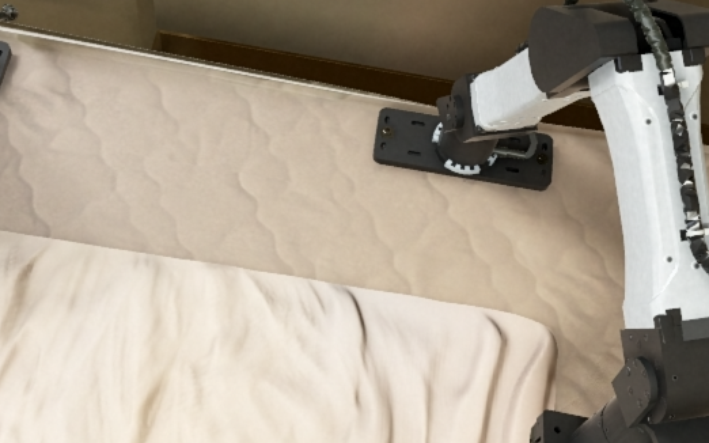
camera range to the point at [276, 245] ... 1036 millimetres
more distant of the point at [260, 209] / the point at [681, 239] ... The point at [260, 209]
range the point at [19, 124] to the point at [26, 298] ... 214 millimetres
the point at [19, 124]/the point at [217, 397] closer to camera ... The point at [217, 397]
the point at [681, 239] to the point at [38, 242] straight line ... 643 millimetres
